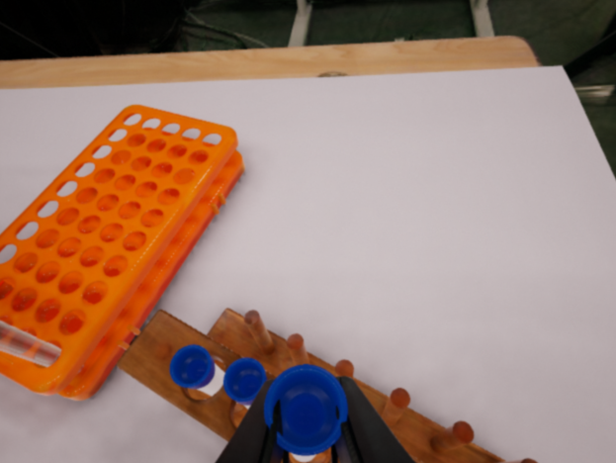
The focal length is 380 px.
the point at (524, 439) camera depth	22.9 cm
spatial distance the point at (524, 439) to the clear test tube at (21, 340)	29.9 cm
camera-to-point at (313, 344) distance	27.2 cm
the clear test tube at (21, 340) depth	21.1 cm
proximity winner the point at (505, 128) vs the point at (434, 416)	the point at (434, 416)
